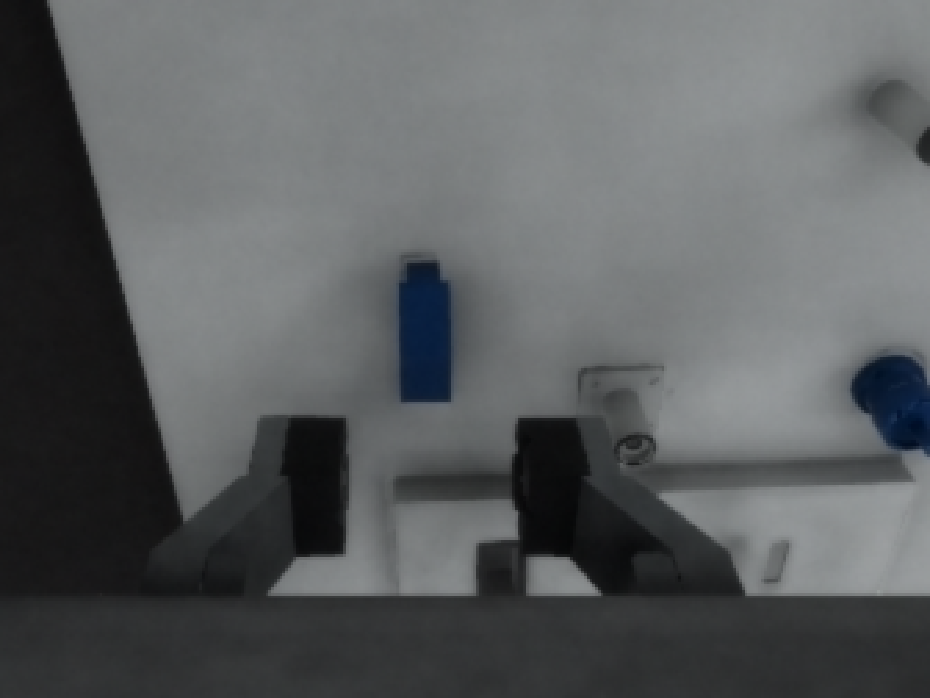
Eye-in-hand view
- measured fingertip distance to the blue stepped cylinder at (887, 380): 4 inches.
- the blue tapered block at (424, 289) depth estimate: 7 inches.
